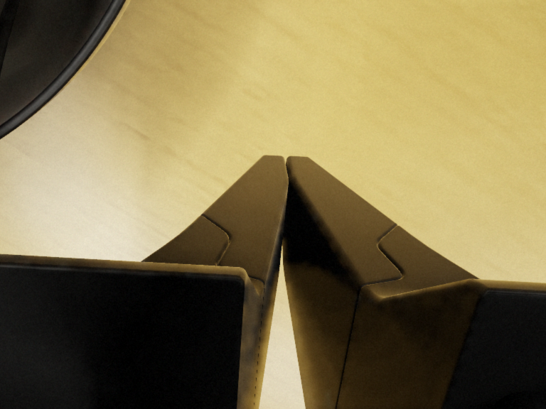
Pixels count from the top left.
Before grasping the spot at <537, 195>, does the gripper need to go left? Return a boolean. false
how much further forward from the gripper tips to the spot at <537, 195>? About 79 millimetres.
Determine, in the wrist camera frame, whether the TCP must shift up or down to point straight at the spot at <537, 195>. The answer is down.
